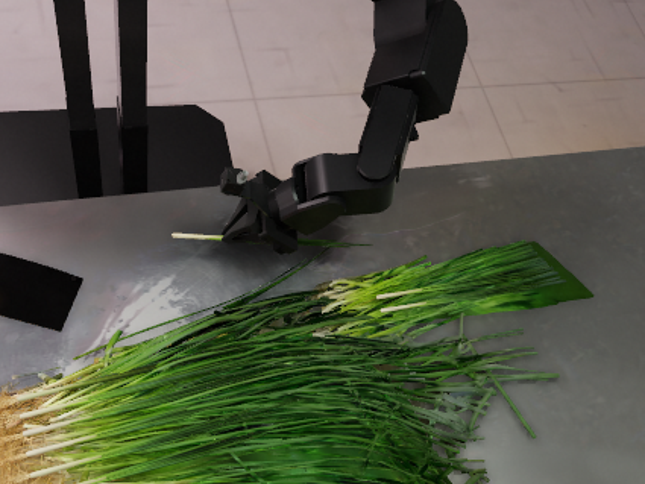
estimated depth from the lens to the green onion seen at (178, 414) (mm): 866
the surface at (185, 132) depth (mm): 1906
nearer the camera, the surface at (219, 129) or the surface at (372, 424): surface at (372, 424)
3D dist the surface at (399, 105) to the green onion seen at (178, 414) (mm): 476
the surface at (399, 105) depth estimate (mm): 962
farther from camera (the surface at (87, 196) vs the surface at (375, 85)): surface at (87, 196)
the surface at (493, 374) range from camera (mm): 1106
